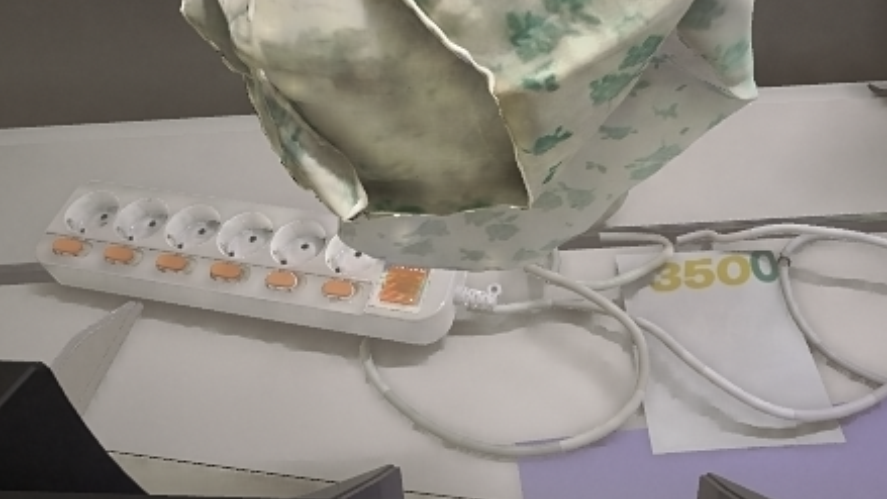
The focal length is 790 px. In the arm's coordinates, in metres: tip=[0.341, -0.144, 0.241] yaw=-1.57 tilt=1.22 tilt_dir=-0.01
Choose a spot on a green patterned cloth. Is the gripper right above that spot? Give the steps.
Green patterned cloth: pixel (374, 51)
Where the gripper would land: below the picture
Error right in the picture ≈ -0.047 m
Error up in the picture ≈ 0.100 m
Picture right, in the arm's axes = (cos(yaw), sin(yaw)) = (cos(-1.57), sin(-1.57)) = (0.001, -1.000)
Picture up, in the arm's axes = (-sin(yaw), cos(yaw)) = (1.000, 0.001)
Move = error right · picture right + error up · picture up = -0.047 · (0.001, -1.000) + 0.100 · (1.000, 0.001) = (0.100, 0.047) m
Target = tip + move = (0.341, -0.144) + (0.100, 0.047) = (0.441, -0.097) m
Distance to move = √(0.100² + 0.047²) = 0.110 m
Lined up (within 0.02 m)? 0.110 ≥ 0.02, so no
